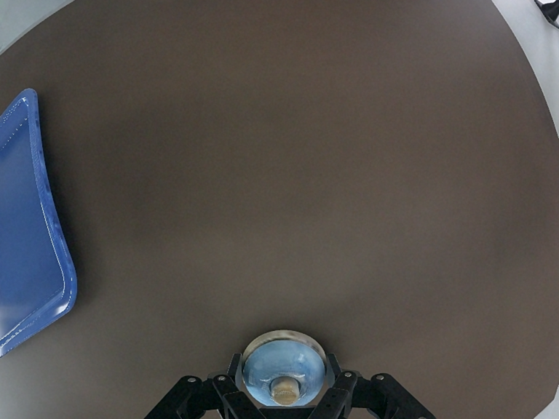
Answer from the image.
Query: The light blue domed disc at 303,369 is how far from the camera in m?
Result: Approximately 0.148 metres.
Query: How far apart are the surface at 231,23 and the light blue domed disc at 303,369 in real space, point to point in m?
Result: Approximately 0.299 metres.
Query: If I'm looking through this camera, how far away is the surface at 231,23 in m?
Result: Approximately 0.203 metres.
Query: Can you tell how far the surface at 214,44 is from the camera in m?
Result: Approximately 0.201 metres.
